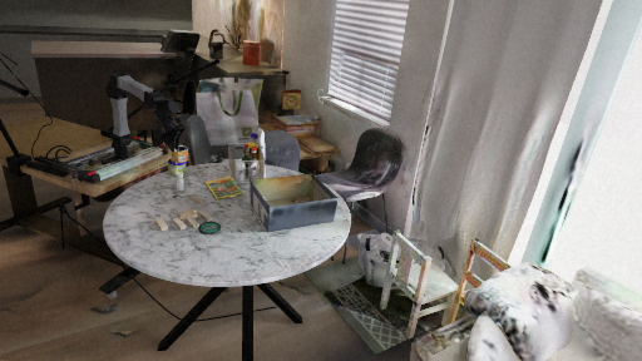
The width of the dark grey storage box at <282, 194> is 0.38 m.
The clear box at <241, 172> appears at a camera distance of 2.03 m.
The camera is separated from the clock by 3.87 m.
